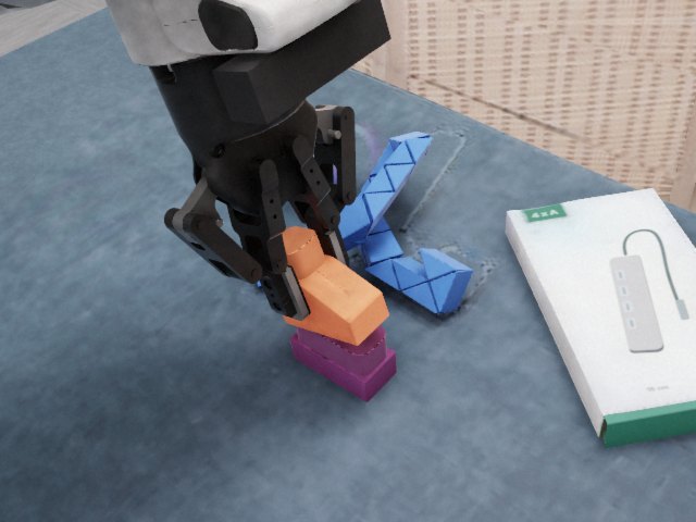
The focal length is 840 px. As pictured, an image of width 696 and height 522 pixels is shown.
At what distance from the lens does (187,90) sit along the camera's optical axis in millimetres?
414

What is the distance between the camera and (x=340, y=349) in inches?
20.16

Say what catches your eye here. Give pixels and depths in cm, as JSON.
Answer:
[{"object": "blue snake puzzle", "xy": [439, 278], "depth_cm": 55.8}, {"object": "orange block", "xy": [358, 311], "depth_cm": 48.8}]

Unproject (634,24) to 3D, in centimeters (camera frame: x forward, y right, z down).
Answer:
(121.1, 41.4, -34.2)

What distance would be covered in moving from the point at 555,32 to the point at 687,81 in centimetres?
21.8

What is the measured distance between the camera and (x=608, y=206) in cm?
61.5

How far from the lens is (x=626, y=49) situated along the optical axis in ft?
4.066

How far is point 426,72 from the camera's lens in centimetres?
131.0

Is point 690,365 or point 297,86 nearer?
point 297,86

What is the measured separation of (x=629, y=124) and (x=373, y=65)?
0.415 meters

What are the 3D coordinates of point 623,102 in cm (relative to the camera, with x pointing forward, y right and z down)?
(130.1, 42.8, -24.6)

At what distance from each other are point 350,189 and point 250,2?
0.175 metres

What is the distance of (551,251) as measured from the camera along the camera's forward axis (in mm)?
583

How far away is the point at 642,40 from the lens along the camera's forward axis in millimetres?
1227

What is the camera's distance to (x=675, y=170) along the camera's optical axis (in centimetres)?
137.3

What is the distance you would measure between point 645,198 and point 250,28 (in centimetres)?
37.2

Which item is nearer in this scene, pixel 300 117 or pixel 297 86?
pixel 297 86

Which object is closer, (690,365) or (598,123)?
(690,365)
